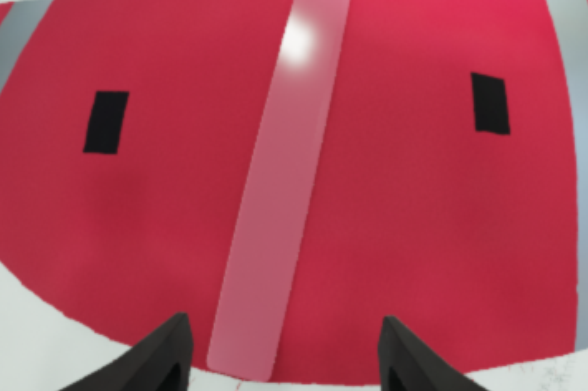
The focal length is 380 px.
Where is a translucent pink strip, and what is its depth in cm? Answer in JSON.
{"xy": [242, 313], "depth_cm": 19.1}
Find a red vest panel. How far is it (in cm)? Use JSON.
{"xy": [497, 50], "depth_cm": 21.1}
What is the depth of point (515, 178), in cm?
19.8
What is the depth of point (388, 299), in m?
0.19
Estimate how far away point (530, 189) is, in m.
0.20
